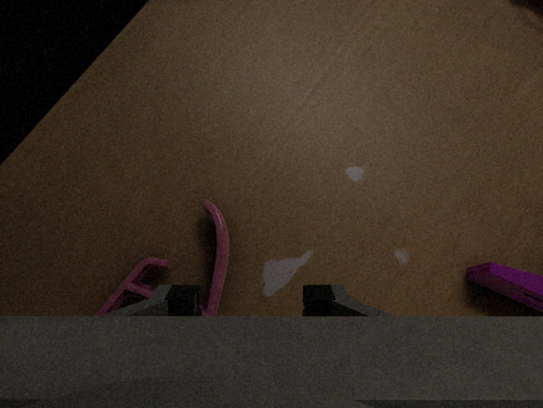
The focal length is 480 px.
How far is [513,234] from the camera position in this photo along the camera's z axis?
30.7 centimetres

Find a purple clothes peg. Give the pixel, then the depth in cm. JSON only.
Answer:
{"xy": [497, 280], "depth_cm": 27.4}

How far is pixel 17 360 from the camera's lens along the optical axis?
0.099 m

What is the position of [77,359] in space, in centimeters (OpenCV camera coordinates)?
(-4.0, 3.2, 10.0)

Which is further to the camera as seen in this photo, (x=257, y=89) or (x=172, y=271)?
(x=257, y=89)

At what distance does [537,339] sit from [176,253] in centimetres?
21.1

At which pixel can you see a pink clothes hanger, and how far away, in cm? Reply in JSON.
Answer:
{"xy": [209, 303], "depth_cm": 25.8}

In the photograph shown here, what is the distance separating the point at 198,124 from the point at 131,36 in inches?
3.00

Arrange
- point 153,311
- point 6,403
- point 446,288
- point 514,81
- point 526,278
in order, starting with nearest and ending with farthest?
point 6,403
point 153,311
point 526,278
point 446,288
point 514,81

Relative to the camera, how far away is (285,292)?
0.284 m

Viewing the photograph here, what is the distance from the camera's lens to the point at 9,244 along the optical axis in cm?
27.7

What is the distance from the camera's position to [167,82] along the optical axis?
1.025 ft

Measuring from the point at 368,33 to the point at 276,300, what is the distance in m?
0.194

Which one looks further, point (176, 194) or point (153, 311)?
point (176, 194)

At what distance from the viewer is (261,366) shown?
97 mm

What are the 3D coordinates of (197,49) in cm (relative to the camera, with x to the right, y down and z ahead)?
(-4.9, -10.2, 32.0)

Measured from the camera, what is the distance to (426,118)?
32.3cm

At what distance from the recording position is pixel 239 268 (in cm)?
28.6

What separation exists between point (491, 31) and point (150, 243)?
279mm
